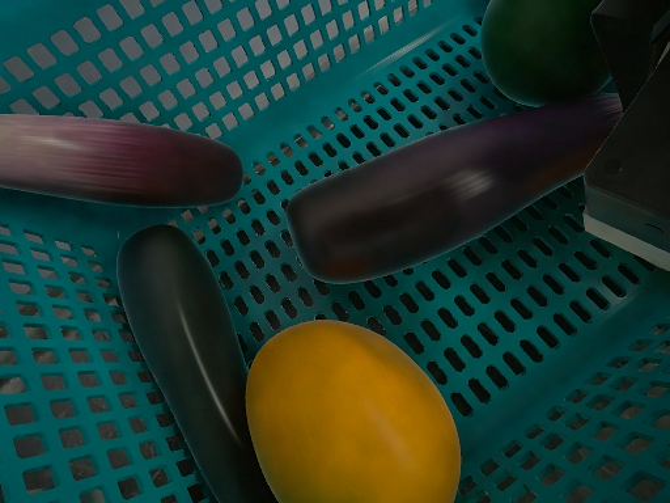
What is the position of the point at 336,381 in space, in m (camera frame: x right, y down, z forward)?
(0.001, 0.040, 0.126)

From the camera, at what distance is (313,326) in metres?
0.150

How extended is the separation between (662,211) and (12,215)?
0.224 m

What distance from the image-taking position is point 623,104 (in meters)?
0.166

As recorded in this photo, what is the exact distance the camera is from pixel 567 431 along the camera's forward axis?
13.6 cm

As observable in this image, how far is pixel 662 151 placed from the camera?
74 mm

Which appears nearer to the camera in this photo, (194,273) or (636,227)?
(636,227)

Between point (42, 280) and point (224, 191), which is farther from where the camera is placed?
point (224, 191)

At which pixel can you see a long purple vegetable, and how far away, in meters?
[56,167], 0.156 meters

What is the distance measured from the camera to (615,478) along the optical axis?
0.341 feet

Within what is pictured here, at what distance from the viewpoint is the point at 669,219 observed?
0.237ft

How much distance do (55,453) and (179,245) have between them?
0.088 m

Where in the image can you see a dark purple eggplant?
(335, 237)

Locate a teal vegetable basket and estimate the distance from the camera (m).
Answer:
[24, 29], 0.159 m

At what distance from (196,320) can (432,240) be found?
101mm

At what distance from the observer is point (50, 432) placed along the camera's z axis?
127mm

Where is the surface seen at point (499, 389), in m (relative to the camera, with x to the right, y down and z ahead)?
(0.069, 0.058, 0.174)

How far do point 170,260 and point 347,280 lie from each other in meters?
0.076

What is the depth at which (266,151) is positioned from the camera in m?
0.238

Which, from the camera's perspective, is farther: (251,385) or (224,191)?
(224,191)
